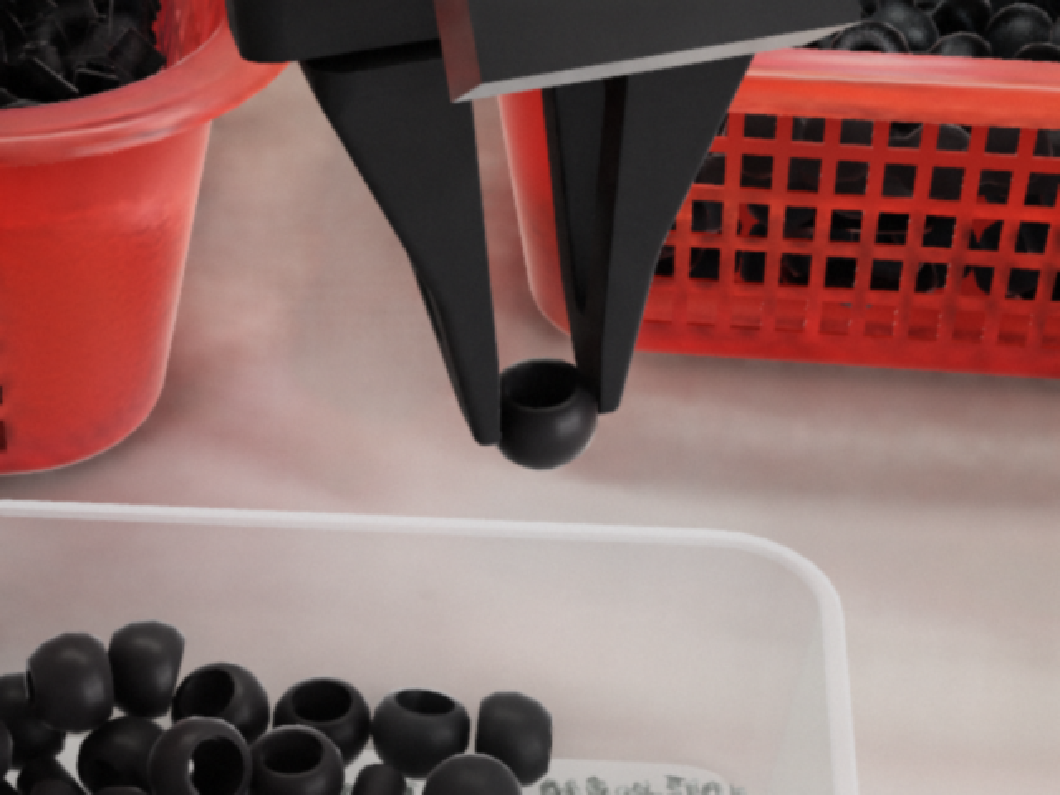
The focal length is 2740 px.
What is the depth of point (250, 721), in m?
0.48
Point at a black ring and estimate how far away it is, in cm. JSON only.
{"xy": [534, 408], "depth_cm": 42.9}
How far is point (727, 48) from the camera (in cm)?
30.2
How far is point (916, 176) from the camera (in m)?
0.56
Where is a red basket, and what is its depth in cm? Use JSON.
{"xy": [913, 330], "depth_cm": 61.3}
